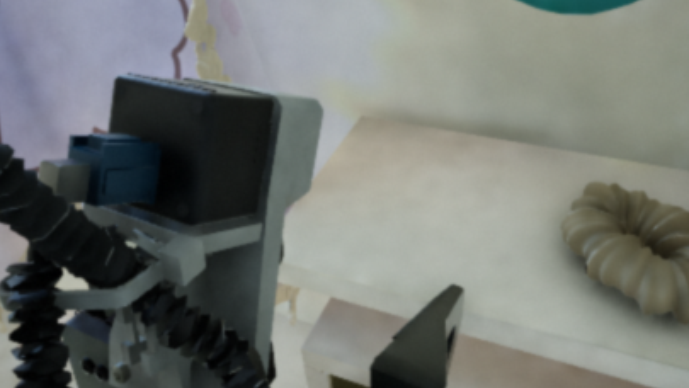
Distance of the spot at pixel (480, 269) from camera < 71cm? yep
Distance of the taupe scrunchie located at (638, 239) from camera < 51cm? yep
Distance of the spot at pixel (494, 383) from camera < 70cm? yep
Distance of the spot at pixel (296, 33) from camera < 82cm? yep
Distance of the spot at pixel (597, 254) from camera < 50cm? yep
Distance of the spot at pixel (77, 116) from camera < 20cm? nope
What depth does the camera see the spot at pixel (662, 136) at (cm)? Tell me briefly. Roughly 32.0cm from the viewpoint.
